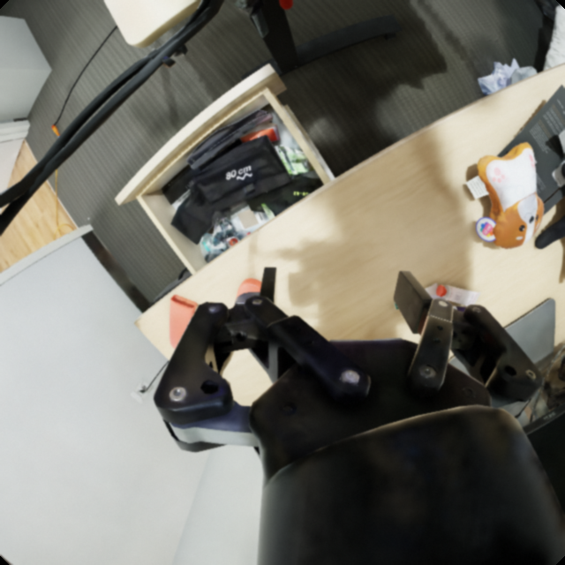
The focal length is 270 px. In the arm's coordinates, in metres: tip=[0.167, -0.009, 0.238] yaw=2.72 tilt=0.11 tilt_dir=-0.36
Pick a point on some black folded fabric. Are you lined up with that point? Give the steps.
Black folded fabric: pixel (209, 148)
Where the gripper would land: (329, 213)
Offset right in the picture: about -0.207 m
Offset up in the picture: about 0.083 m
Picture right, in the arm's axes = (cos(yaw), sin(yaw)) = (cos(2.72), sin(2.72)) = (-0.912, 0.409)
Picture up, in the arm's axes = (-sin(yaw), cos(yaw)) = (-0.409, -0.912)
Move = offset right * picture right + offset up * picture up = -0.207 * (-0.912, 0.409) + 0.083 * (-0.409, -0.912) = (0.155, -0.160) m
New position = tip + move = (0.167, -0.009) + (0.155, -0.160) = (0.322, -0.169) m
Length of the move = sqrt(0.155^2 + (-0.160)^2) = 0.223 m
Lined up (within 0.02 m)? 0.223 >= 0.02, so no
